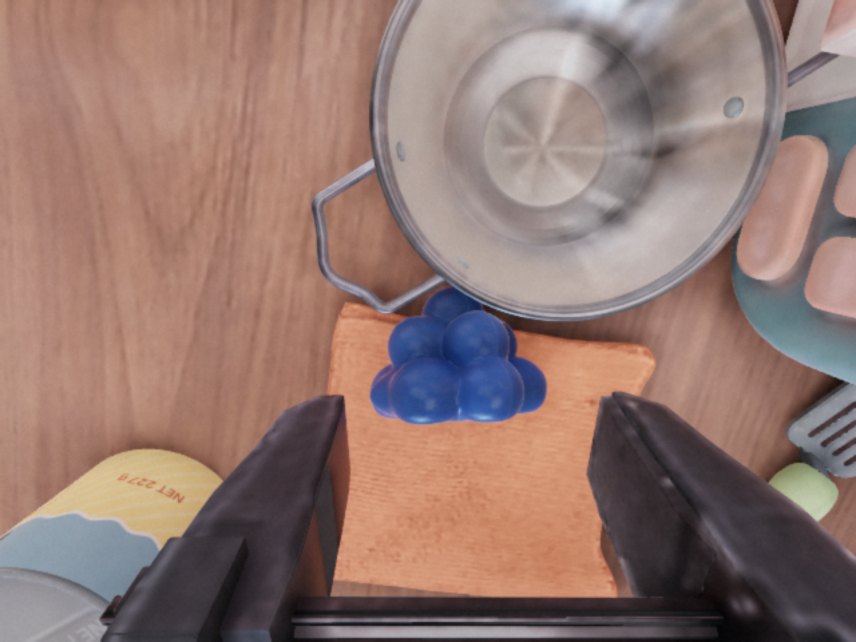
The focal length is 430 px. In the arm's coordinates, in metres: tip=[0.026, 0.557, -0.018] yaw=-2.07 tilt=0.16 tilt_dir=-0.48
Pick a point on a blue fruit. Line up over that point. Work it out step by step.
Blue fruit: at (439, 359)
Where the gripper would land: (466, 418)
Offset right in the picture ≈ -0.007 m
Offset up in the picture ≈ 0.012 m
Picture right, in the arm's axes = (cos(yaw), sin(yaw)) = (cos(-2.07), sin(-2.07)) = (-0.479, -0.878)
Picture up, in the arm's axes = (-sin(yaw), cos(yaw)) = (0.878, -0.479)
Move = offset right * picture right + offset up * picture up = -0.007 * (-0.479, -0.878) + 0.012 * (0.878, -0.479) = (0.014, 0.000) m
Target = tip + move = (0.026, 0.557) + (0.014, 0.000) = (0.040, 0.557) m
Distance to move = sqrt(0.014^2 + 0.000^2) = 0.014 m
Lined up already (within 0.02 m)? 0.014 < 0.02, so yes
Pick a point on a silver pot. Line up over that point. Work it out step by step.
Silver pot: at (574, 170)
Where the gripper would land: (466, 418)
Offset right in the picture ≈ 0.035 m
Offset up in the picture ≈ 0.060 m
Picture right, in the arm's axes = (cos(yaw), sin(yaw)) = (cos(-2.07), sin(-2.07)) = (-0.479, -0.878)
Picture up, in the arm's axes = (-sin(yaw), cos(yaw)) = (0.878, -0.479)
Move = offset right * picture right + offset up * picture up = 0.035 * (-0.479, -0.878) + 0.060 * (0.878, -0.479) = (0.036, -0.059) m
Target = tip + move = (0.026, 0.557) + (0.036, -0.059) = (0.062, 0.498) m
Distance to move = sqrt(0.036^2 + (-0.059)^2) = 0.069 m
Lined up already (within 0.02 m)? 0.069 >= 0.02, so no
